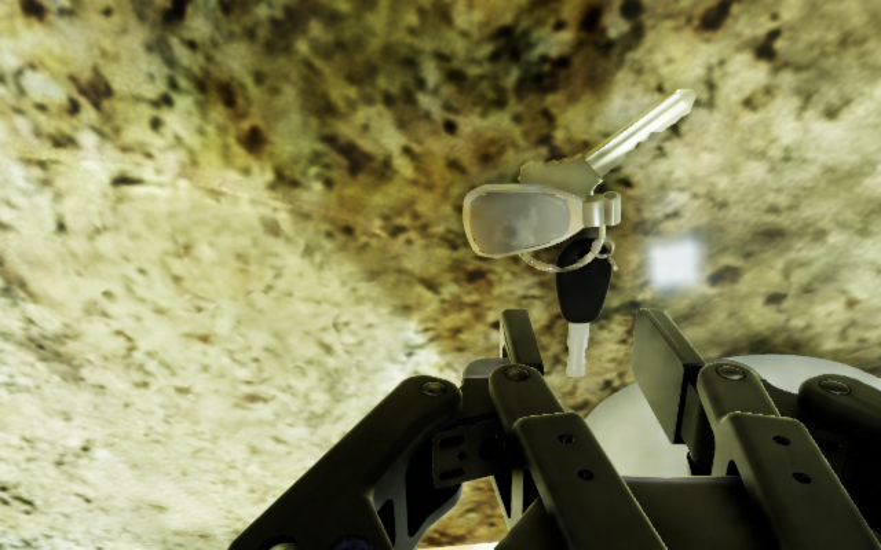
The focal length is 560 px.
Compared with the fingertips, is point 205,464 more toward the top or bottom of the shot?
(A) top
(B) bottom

B

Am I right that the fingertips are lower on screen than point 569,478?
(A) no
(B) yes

A

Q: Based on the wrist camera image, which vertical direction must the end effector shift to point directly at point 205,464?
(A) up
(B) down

B

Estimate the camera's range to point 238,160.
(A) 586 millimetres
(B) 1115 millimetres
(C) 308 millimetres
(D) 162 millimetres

D

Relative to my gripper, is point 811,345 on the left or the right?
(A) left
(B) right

B

